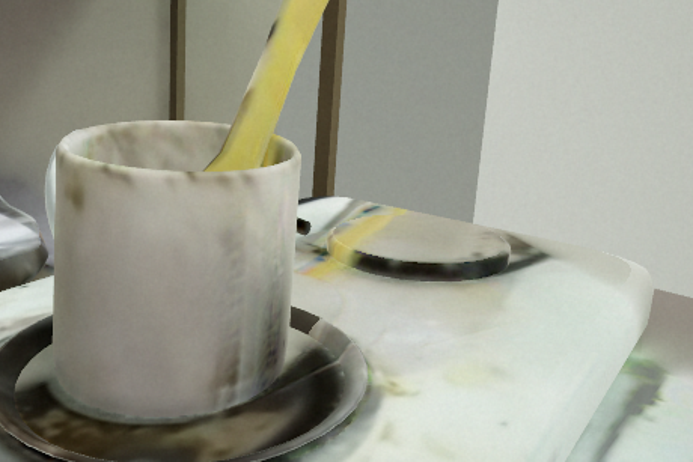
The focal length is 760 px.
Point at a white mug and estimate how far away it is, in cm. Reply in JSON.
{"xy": [175, 300], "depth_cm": 21.6}
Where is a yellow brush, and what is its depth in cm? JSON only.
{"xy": [267, 83], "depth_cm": 26.4}
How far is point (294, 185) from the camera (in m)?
0.235
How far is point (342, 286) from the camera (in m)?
0.339
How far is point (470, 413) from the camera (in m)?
0.237
